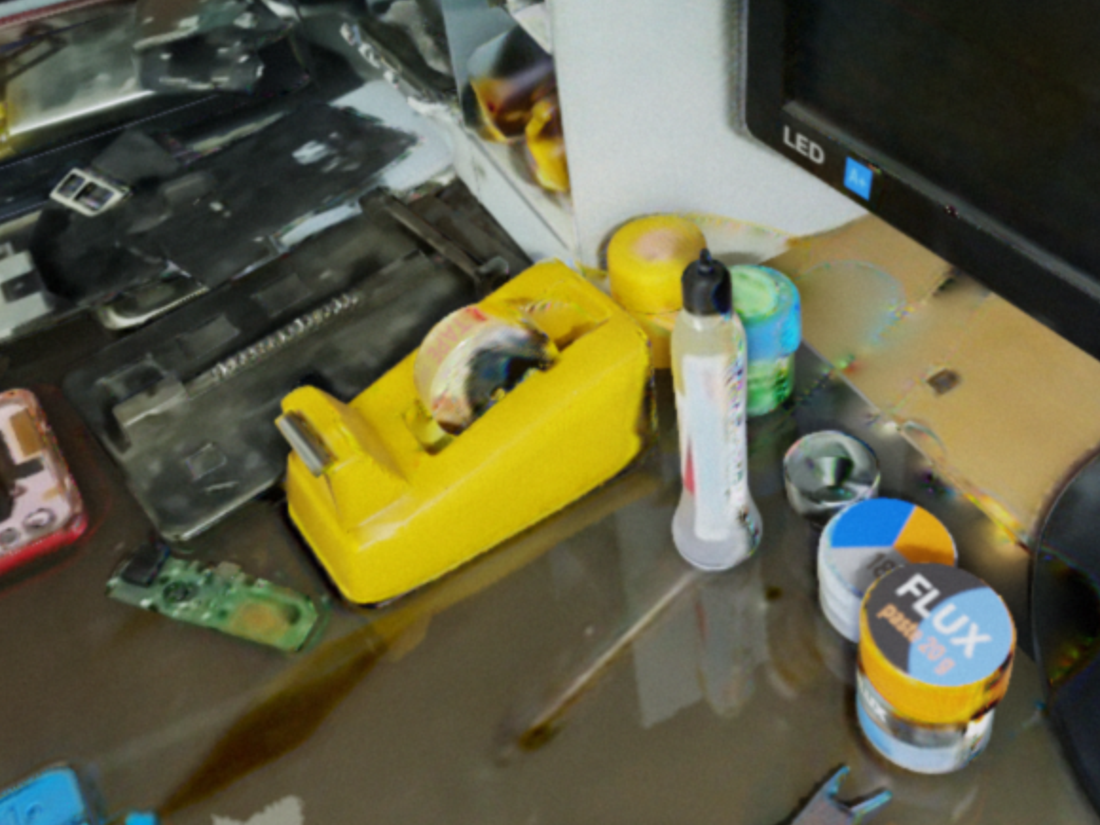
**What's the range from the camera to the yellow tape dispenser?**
Close to 0.367 m.

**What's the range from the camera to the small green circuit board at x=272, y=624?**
Close to 0.355 m.

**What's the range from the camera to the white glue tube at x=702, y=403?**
Close to 0.319 m.

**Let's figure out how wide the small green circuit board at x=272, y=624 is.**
About 0.020 m across.

